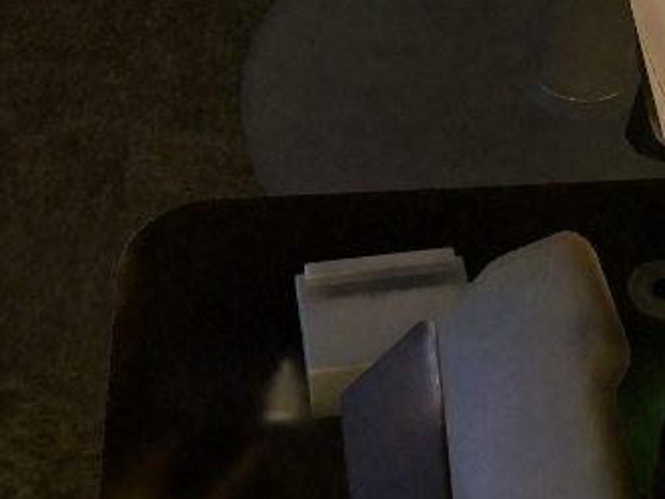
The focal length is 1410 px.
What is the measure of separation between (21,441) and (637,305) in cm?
93.9

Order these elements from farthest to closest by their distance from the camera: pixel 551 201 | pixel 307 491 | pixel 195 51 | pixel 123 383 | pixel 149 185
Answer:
pixel 195 51
pixel 149 185
pixel 551 201
pixel 123 383
pixel 307 491

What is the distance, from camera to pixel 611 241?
0.368m

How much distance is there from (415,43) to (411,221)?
3.812ft

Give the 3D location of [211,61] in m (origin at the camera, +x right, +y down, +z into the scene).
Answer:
(-0.129, -0.201, 1.518)

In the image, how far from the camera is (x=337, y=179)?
1394mm

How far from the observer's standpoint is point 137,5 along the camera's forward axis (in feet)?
5.190

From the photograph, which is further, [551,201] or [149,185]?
[149,185]

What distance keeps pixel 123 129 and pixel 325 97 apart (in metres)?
0.208

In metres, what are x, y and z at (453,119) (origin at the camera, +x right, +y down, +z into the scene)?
(0.123, -0.133, 1.434)

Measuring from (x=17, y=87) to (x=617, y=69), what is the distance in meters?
0.622

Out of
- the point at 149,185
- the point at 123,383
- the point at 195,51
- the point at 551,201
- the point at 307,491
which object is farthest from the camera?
the point at 195,51

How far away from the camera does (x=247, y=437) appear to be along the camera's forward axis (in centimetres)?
33.2

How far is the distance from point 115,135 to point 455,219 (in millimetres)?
1109

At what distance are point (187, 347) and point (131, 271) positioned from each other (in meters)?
0.029

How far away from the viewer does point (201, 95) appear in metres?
1.484

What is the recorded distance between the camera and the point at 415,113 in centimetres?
144.4

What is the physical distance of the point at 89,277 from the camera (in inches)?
52.29

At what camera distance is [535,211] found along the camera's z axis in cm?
37.6

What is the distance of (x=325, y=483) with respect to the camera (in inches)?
12.73

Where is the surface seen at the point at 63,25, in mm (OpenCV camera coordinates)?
(-292, -244, 1563)
